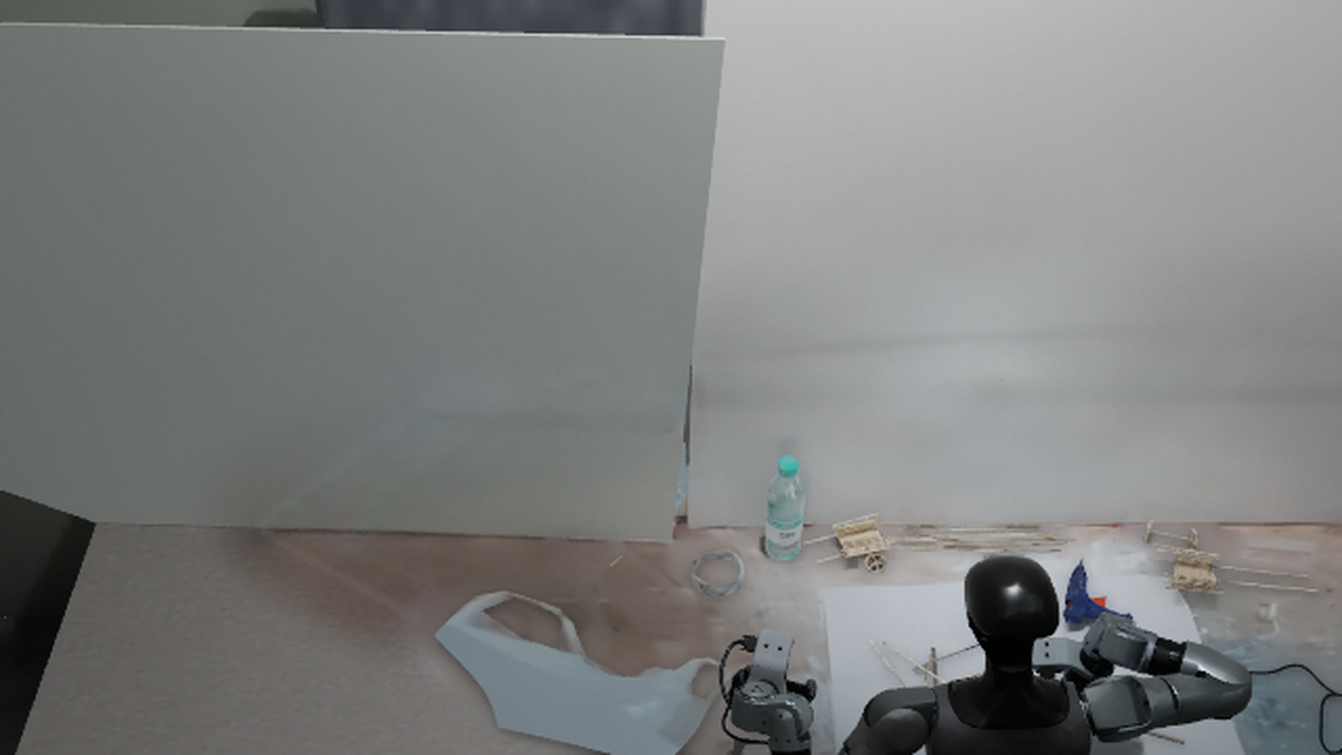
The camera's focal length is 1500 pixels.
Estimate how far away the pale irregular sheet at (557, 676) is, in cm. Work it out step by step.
Actual span: about 45.7 cm
Opposite edges: (436, 636), (700, 724)
Apparent span = sqrt((700 - 436)^2 + (724 - 636)^2) = 278 px
Depth = focal length * actual span / apparent span = 1500 * 45.7 / 278 = 246.6 cm
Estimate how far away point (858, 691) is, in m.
2.356
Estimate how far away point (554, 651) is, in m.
2.394
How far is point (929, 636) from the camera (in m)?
2.436
